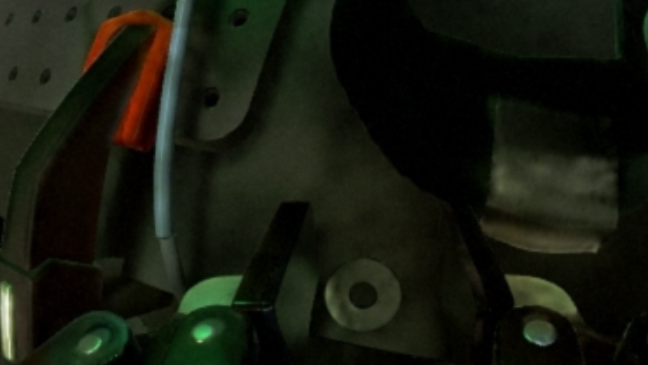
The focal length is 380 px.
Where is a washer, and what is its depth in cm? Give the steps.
Position in the image: (332, 297)
Edges: (325, 294), (401, 294)
Size in the image = 401 - 325 = 76 px
True size ~ 2.0 cm
Depth = focal length * true size / size in the image = 380 * 2.0 / 76 = 10.0 cm
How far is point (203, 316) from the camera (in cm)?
4.9
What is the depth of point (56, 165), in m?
0.065
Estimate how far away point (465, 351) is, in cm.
6.3
